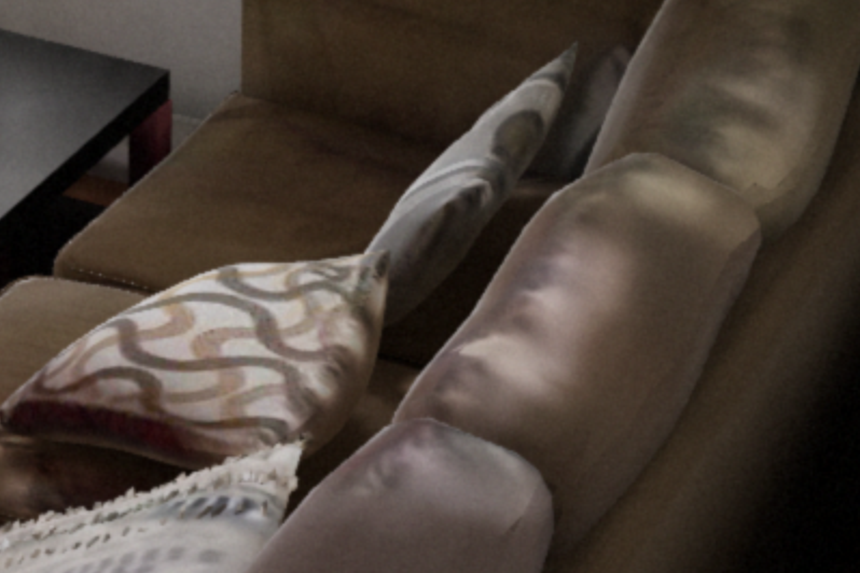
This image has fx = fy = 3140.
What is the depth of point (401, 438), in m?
3.211
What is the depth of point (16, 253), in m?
4.799
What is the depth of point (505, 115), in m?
4.196
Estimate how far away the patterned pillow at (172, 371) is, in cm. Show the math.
Real span ≈ 45.3 cm
Edges: (21, 386), (376, 353)
Span in pixels = sqrt((376 - 21)^2 + (386 - 353)^2) = 357 px
Distance from the camera = focal length * real span / span in pixels = 3140 * 45.3 / 357 = 398.4 cm
